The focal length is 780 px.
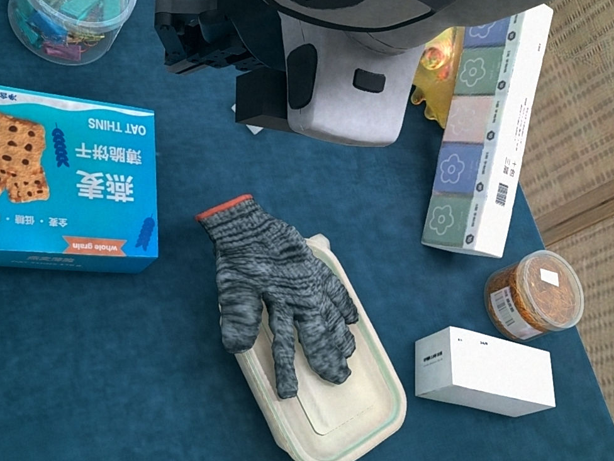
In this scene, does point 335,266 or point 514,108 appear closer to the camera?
point 335,266

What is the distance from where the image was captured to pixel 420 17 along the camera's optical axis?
0.32m

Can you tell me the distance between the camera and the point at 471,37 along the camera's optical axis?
0.84m

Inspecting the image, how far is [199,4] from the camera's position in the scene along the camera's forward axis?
45.6cm

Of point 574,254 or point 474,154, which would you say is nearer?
point 474,154

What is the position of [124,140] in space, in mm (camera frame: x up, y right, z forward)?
(74, -151, 643)

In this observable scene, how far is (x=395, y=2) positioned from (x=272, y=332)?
1.181 ft

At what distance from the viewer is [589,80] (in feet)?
4.80

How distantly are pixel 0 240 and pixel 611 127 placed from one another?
1.18 metres

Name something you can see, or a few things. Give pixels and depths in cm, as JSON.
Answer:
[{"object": "white box", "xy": [462, 380], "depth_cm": 71.7}, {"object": "knit glove", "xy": [250, 267], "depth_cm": 61.9}, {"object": "colourful tissue pack", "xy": [461, 187], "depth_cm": 80.6}, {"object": "container", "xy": [257, 390], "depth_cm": 62.2}]

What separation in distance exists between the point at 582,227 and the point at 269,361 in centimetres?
101.1

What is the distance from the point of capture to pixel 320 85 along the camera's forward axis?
0.38 m

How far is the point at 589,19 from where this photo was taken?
4.780 ft

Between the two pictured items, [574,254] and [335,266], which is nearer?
[335,266]

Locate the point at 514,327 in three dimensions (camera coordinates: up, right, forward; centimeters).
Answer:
(-10.2, 22.0, 82.3)

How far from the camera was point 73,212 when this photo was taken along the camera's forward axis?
0.60 metres

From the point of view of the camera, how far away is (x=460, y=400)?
2.502 ft

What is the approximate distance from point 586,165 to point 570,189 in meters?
0.06
